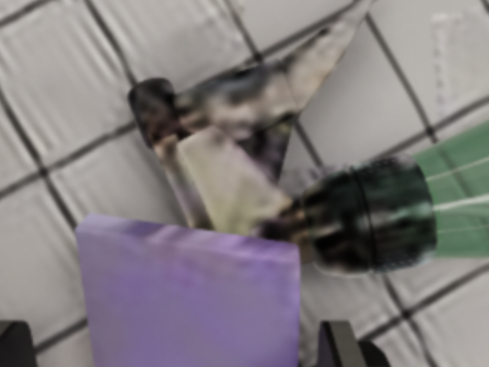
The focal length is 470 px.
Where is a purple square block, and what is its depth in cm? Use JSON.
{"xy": [197, 313], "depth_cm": 12.3}
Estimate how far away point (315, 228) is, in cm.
12.4
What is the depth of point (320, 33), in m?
0.139
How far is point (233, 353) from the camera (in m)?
0.129
